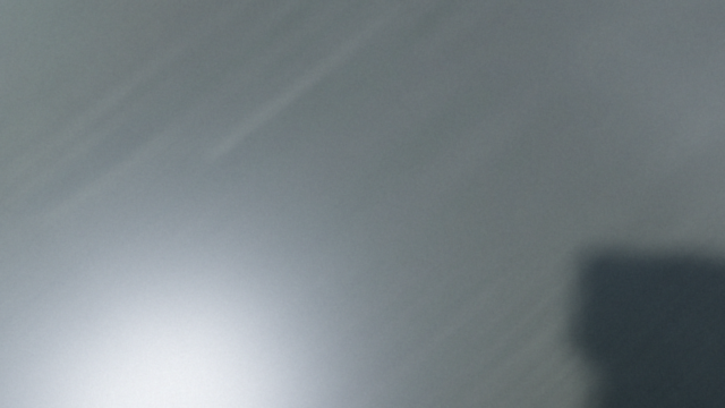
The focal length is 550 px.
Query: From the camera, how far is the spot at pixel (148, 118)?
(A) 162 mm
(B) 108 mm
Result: A
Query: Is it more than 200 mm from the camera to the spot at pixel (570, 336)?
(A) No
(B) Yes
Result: A
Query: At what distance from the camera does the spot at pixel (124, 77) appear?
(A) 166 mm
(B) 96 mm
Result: A
